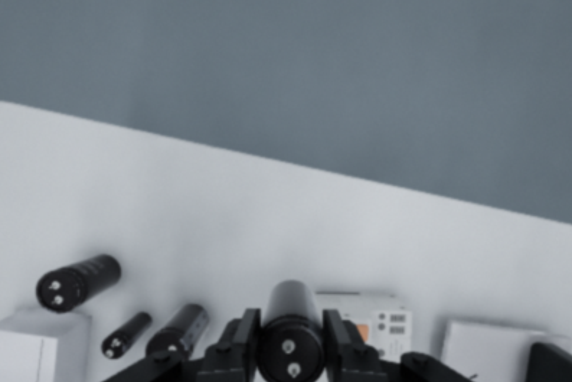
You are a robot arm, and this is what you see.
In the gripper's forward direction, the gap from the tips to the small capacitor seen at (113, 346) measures 7.2 centimetres.
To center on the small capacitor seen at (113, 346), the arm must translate left.
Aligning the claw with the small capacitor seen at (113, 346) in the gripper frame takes 12.3 centimetres left and 4.1 centimetres down.
